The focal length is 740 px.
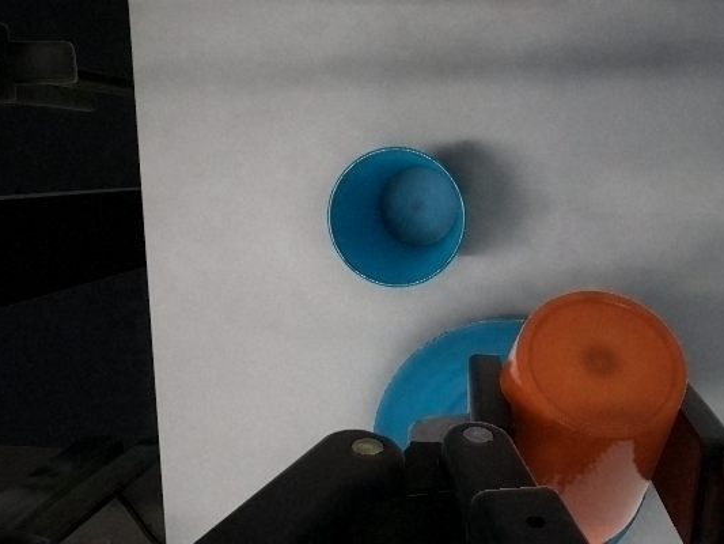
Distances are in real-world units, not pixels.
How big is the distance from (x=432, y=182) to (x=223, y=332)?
3.96 inches

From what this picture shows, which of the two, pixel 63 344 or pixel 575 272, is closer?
pixel 575 272

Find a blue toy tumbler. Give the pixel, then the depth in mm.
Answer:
(368, 218), 255 mm

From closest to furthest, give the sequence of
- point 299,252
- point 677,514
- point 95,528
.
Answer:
point 677,514
point 299,252
point 95,528

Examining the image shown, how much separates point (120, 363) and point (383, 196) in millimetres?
632

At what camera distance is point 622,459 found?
130mm

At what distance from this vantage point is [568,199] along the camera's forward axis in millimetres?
256

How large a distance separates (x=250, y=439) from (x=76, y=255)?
33.1 centimetres

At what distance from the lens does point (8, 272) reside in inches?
19.42

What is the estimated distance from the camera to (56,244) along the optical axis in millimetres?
543

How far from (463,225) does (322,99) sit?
0.09 metres

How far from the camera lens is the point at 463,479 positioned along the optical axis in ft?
0.36

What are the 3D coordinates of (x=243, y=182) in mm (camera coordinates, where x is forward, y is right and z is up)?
(280, -44, 33)

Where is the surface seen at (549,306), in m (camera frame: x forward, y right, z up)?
(0.140, 0.036, -0.007)

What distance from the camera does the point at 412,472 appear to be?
12.1 centimetres

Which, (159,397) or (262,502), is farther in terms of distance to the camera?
(159,397)

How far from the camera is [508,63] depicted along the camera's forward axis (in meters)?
0.25

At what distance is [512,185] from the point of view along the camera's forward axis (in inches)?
10.21
